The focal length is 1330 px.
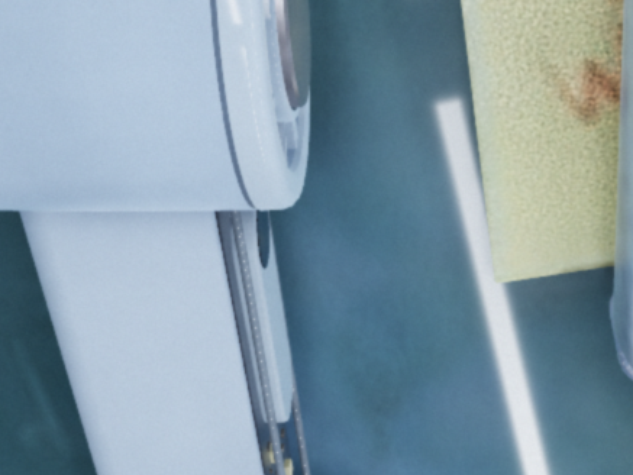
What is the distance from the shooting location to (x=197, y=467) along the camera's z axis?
0.795 ft

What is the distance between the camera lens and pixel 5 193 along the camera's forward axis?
0.633ft

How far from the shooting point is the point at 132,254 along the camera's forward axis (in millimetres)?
212

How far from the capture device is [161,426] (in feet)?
0.775

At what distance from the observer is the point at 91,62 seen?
175 mm

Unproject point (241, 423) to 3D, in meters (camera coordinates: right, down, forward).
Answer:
(-0.013, 0.032, 0.235)

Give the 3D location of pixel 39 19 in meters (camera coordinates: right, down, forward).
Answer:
(-0.036, -0.028, 0.174)

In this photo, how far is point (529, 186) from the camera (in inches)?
9.72

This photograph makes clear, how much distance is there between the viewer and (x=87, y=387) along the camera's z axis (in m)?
0.231

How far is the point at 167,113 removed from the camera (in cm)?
17.7

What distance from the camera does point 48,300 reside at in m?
0.222

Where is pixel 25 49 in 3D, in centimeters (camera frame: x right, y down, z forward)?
(-3.8, -2.4, 17.6)
